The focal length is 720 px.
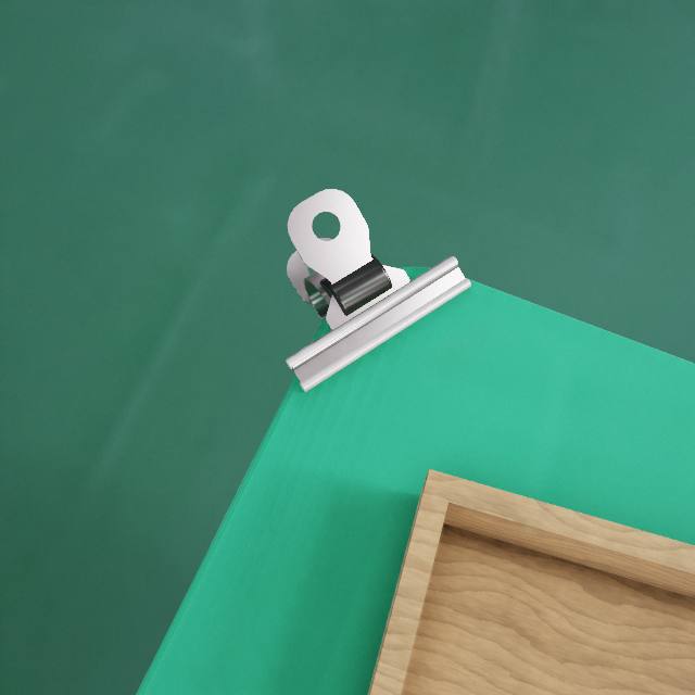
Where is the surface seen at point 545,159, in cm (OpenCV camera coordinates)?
(31.4, -29.9, 114.1)

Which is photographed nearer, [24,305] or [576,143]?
[24,305]

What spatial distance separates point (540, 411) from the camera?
0.262 m

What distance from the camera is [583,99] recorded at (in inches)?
46.66

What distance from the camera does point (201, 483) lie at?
955 millimetres

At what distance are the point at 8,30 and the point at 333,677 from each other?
1380mm

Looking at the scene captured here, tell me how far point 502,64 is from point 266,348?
63.9 cm

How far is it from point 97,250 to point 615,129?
0.840 meters

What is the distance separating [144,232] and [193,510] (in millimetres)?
439

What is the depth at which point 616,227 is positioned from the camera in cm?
108.9

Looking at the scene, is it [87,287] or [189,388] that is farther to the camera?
[87,287]

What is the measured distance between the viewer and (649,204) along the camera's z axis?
3.620 feet

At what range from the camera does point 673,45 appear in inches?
48.22

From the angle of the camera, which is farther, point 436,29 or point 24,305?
point 436,29

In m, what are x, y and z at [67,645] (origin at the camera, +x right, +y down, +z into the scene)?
(-0.343, 0.365, 0.882)

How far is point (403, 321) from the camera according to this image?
0.895 feet

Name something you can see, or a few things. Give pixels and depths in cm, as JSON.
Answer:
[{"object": "silver bulldog clip", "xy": [346, 274], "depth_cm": 26.8}]

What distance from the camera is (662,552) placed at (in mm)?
204
